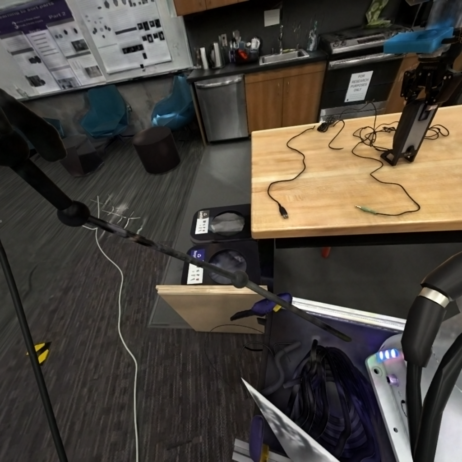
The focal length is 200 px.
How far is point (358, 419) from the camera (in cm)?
34.2
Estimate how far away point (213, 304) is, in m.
0.916
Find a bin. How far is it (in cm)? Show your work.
Pixel: (225, 224)
Edge pixels: (212, 220), (243, 227)
Span in pixels = sqrt((243 - 212)^2 + (227 - 220)^2) = 32 px
Physical span: about 19.9 cm
Depth = focal length * physical span / span in pixels = 200 * 19.9 / 32 = 124.4 cm
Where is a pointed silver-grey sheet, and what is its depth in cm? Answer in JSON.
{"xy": [285, 431], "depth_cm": 31.9}
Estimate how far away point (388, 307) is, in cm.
123.1
